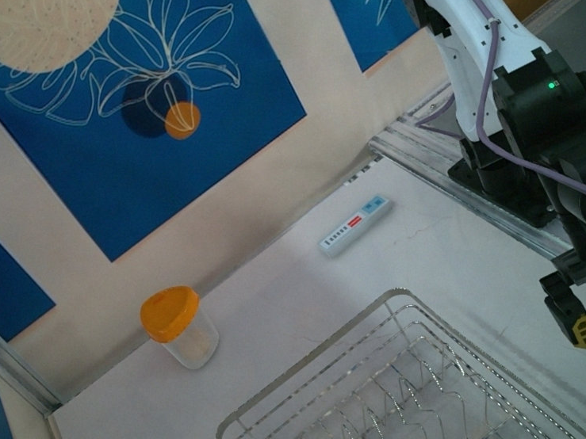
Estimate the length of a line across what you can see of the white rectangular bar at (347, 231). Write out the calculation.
Physical span ≈ 13.6 cm
Edges: (323, 251), (387, 198)
Span in the image = sqrt((387 - 323)^2 + (251 - 198)^2) = 83 px
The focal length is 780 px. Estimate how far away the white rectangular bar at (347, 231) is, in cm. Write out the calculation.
Distance from the camera = focal length * physical span / span in the image = 780 * 13.6 / 83 = 127.8 cm
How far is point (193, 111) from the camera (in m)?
1.256
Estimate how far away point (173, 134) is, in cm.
125.6
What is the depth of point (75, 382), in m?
1.369
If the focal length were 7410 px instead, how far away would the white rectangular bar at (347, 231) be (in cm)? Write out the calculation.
Distance from the camera = focal length * physical span / span in the image = 7410 * 13.6 / 83 = 1214.2 cm
